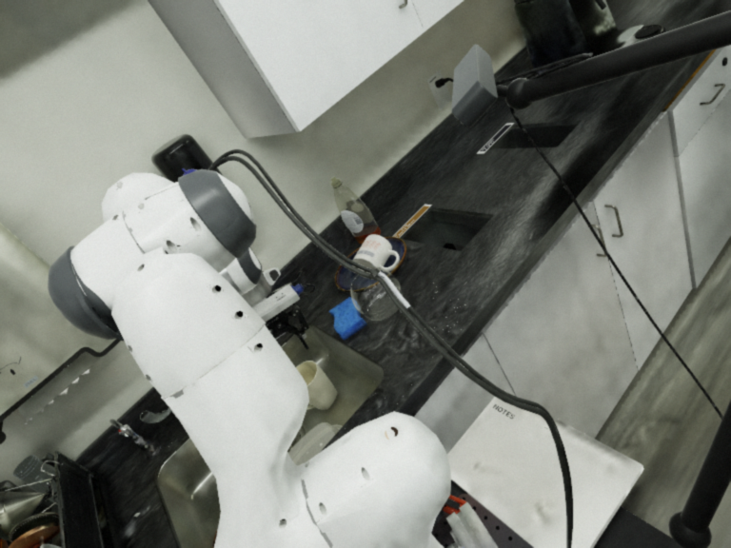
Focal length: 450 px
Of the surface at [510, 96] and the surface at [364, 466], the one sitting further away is the surface at [510, 96].
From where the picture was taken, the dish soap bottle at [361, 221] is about 135.9 cm away.
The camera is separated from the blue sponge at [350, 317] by 112.9 cm.
